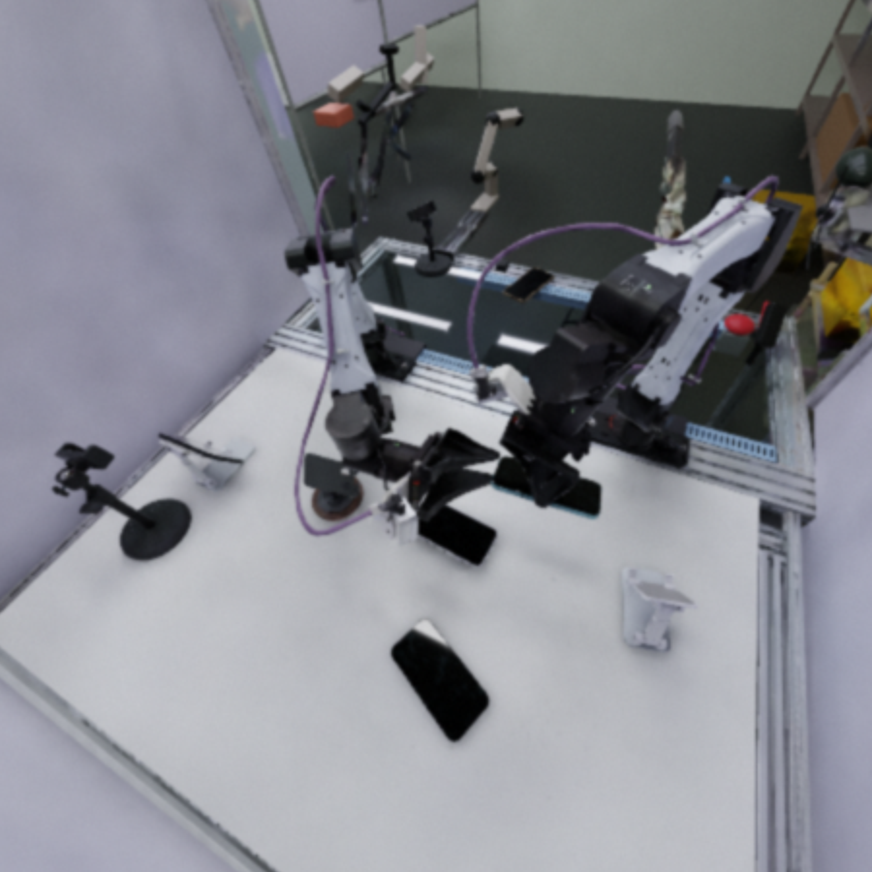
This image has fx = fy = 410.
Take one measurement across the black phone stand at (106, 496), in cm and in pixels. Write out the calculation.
True span ≈ 21.0 cm
Opposite edges: (64, 467), (176, 544)
Apparent span = √((176 − 64)² + (544 − 467)²) = 136 px
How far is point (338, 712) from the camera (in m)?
0.562
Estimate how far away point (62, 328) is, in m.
0.670
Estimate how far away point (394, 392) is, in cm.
92.5
